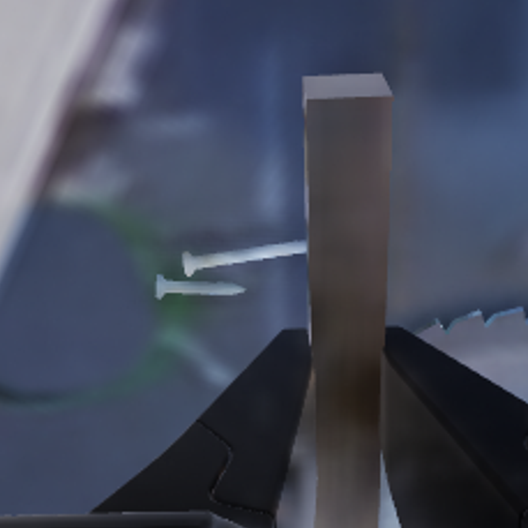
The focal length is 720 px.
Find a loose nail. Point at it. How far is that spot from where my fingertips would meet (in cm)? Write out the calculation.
Where the fingertips would meet: pixel (333, 362), depth ≈ 10.8 cm
Loose nail: pixel (206, 261), depth ≈ 15.5 cm
Ahead = object depth - fingertip depth = 15.5 - 10.8 = 4.7 cm
Right of the fingertips ≈ -2.2 cm
Down from the fingertips ≈ -1.0 cm
Straight-line distance = sqrt(ahead^2 + right^2 + down^2) = sqrt(4.7^2 + (-2.2)^2 + (-1.0)^2) = 5.3 cm
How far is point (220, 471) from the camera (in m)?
0.063
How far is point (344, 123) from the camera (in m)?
0.082
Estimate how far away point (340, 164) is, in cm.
8.4
